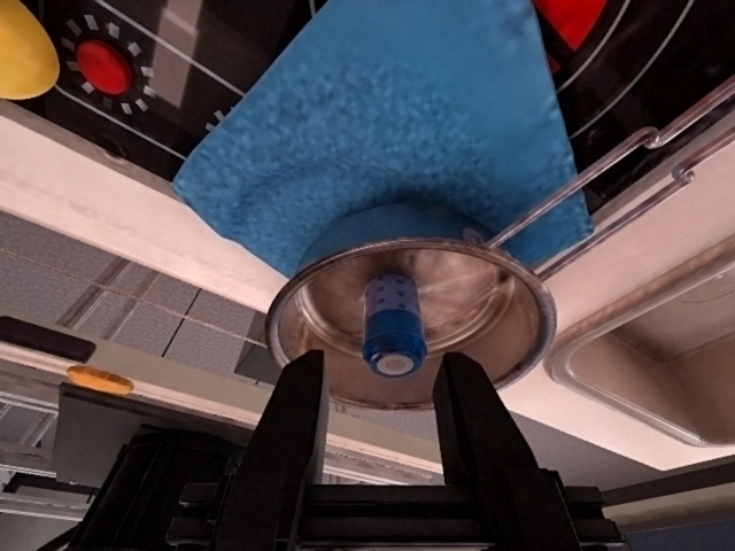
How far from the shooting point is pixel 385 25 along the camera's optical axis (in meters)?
0.074

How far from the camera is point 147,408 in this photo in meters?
0.222

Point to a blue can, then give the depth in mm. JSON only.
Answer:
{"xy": [397, 307], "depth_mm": 109}

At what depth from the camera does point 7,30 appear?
2.70 inches

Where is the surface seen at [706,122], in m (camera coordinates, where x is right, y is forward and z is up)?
(0.100, 0.093, 0.045)

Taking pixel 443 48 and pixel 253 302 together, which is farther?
pixel 253 302

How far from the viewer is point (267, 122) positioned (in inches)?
3.50

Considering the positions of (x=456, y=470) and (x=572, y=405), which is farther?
(x=572, y=405)

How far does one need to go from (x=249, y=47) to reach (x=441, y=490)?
0.396 ft

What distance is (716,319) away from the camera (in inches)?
10.08

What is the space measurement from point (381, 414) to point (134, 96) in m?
1.792

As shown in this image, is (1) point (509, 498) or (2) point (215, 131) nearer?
(1) point (509, 498)

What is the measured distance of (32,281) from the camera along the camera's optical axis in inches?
41.44

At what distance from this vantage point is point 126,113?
9.4 centimetres

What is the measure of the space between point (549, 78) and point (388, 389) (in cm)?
12.9

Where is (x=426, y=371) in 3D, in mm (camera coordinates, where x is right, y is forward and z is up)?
(28, 153, -46)

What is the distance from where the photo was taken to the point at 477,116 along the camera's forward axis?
87 mm

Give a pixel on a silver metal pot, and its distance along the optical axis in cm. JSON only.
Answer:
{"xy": [445, 265], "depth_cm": 12.2}
